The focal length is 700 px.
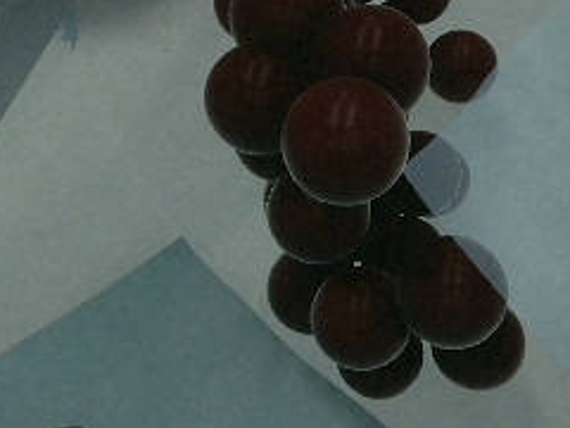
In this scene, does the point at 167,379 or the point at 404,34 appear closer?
the point at 404,34

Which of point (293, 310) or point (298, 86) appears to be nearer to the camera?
point (298, 86)

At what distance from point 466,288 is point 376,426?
51 millimetres

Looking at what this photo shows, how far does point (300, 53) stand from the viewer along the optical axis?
0.389 feet

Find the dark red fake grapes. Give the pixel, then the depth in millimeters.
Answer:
(269, 101), 117 millimeters

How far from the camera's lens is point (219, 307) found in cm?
17.1

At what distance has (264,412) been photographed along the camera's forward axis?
15.8 cm

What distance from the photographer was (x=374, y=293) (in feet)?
0.434

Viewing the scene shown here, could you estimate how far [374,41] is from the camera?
10.9 centimetres

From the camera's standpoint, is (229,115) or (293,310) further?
(293,310)

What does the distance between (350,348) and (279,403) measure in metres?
0.036

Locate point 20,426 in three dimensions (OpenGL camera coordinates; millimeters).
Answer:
(-50, -40, -141)

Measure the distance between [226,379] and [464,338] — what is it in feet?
0.199

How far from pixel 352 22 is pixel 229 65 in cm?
2.3

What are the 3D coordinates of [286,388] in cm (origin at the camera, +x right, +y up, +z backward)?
(0.1, -3.9, -16.3)

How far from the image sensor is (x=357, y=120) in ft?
0.328

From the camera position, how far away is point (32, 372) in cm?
14.7

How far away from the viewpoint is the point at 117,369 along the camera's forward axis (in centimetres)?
15.6
